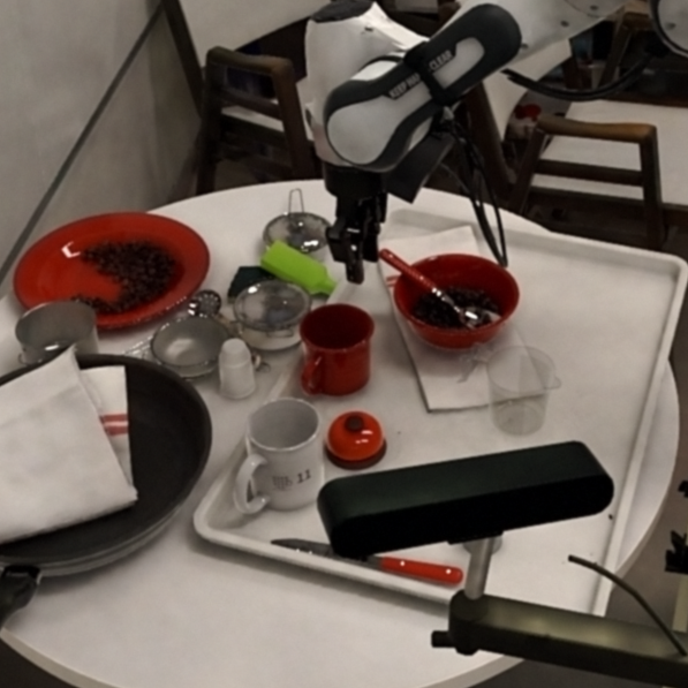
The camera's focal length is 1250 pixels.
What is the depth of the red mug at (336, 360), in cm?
153.2
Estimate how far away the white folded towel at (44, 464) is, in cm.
135.0
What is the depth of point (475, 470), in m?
0.723
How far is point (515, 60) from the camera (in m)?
1.193
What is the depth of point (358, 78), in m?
1.277
